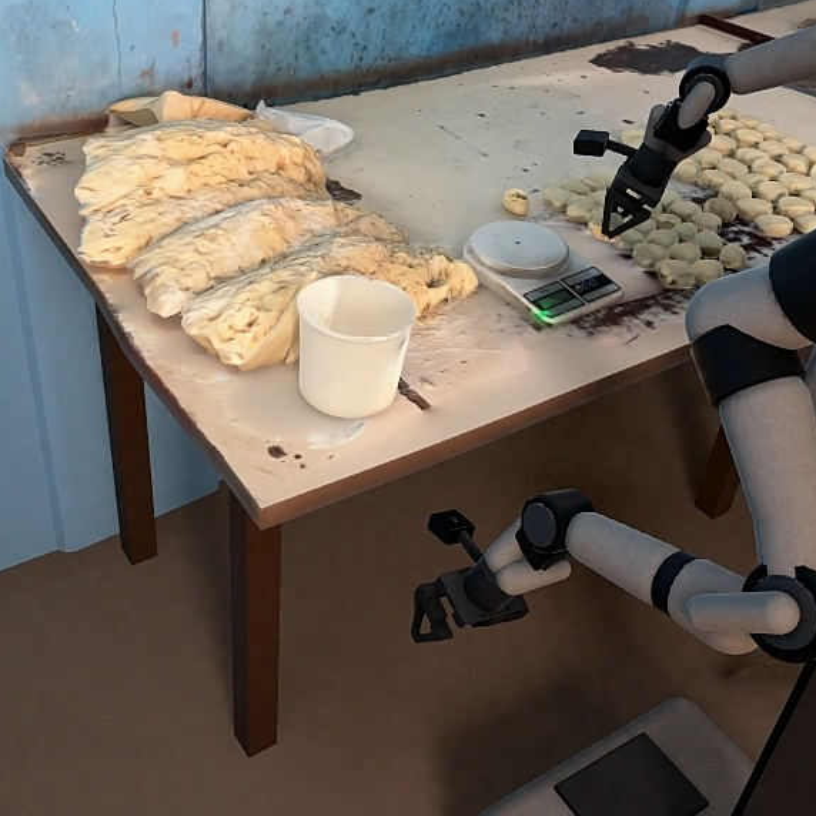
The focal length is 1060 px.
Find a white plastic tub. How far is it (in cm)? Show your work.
Pixel: (335, 360)
Opposite edges: (356, 275), (356, 417)
Apparent span = 417 - 275 = 142 px
Real span ≈ 17.8 cm
Depth = focal length × real span / apparent span = 1060 × 17.8 / 142 = 132.9 cm
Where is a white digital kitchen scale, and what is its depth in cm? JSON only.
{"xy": [535, 258], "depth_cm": 151.9}
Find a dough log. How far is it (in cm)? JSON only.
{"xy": [236, 331], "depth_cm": 130.8}
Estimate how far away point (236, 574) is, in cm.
167.1
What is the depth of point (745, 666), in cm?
215.0
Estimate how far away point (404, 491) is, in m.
2.500
